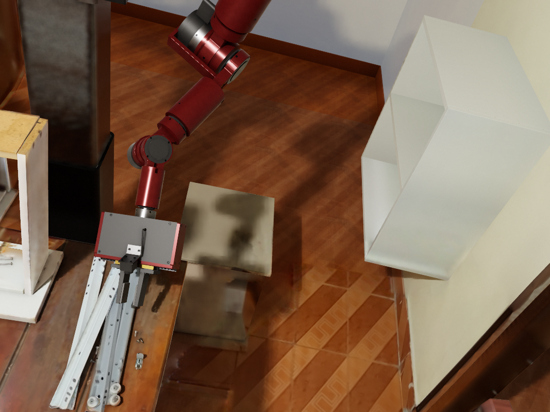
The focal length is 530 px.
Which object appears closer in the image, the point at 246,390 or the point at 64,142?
the point at 64,142

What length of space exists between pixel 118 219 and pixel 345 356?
1.284m

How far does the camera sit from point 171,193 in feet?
7.794

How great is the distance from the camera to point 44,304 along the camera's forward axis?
0.972 meters

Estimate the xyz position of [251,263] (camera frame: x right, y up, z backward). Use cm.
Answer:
(-7.1, -17.7, -161.3)

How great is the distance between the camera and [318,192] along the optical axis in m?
2.608

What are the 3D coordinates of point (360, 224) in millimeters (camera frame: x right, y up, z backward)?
(405, -87, -2513)

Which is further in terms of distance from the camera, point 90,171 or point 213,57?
point 90,171

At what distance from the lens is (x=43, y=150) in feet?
2.666

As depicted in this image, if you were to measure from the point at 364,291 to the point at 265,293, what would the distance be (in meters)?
0.436

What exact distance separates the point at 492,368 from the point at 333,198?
1251 millimetres

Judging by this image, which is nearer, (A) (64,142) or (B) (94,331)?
(B) (94,331)

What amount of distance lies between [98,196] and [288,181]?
1.391 metres

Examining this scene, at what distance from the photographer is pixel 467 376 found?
1.542 metres

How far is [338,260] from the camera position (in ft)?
7.595

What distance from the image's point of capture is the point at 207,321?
184.0 cm

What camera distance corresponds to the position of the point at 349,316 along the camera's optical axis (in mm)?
2108

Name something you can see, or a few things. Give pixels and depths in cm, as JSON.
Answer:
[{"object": "white drawer slide", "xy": [68, 380], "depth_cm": 85.9}, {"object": "grey drawer slides", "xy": [109, 342], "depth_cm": 93.7}]
